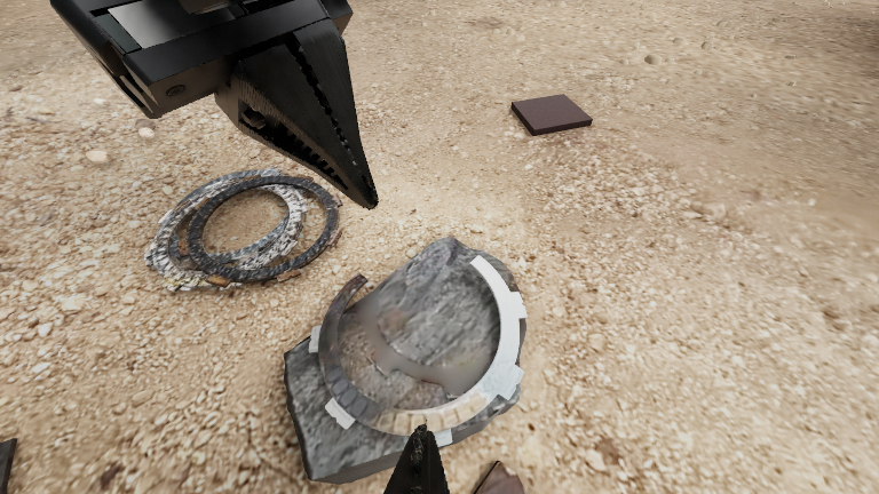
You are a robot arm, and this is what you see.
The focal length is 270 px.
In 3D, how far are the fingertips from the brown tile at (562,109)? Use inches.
about 14.6 in

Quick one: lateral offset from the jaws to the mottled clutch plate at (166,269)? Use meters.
left 0.199 m

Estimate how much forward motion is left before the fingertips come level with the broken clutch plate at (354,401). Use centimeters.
about 3.8 cm

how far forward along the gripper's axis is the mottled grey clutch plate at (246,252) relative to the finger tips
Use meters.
about 0.146 m

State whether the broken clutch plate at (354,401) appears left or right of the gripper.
left

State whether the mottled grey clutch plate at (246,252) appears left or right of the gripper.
left

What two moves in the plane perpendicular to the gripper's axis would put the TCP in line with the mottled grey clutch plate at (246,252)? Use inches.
left 5.9 in and up 0.7 in

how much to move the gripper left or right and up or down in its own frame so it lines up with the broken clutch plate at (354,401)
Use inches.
left 1.4 in and down 0.9 in

